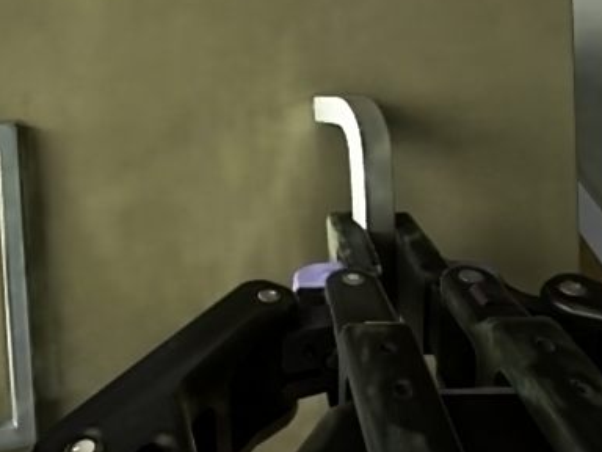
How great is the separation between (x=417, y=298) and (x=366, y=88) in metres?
0.071

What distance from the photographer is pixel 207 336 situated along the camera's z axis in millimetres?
107

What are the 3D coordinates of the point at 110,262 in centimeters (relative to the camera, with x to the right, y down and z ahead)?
(-5.5, 0.9, 16.6)

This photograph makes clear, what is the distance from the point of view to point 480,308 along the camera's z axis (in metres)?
0.117

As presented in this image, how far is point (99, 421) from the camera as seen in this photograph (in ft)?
0.287

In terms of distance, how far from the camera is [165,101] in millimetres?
162

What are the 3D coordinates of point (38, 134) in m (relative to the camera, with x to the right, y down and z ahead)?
(-0.073, -0.026, 0.152)

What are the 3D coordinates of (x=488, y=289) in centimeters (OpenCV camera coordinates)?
(3.6, 1.1, 12.3)

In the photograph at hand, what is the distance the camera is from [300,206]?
0.182m

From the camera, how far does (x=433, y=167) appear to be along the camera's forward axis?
195mm

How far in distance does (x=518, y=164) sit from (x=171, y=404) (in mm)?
156

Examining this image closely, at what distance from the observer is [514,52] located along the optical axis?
19.8 centimetres

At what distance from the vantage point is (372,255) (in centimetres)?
14.2

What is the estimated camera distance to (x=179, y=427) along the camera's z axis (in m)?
0.087
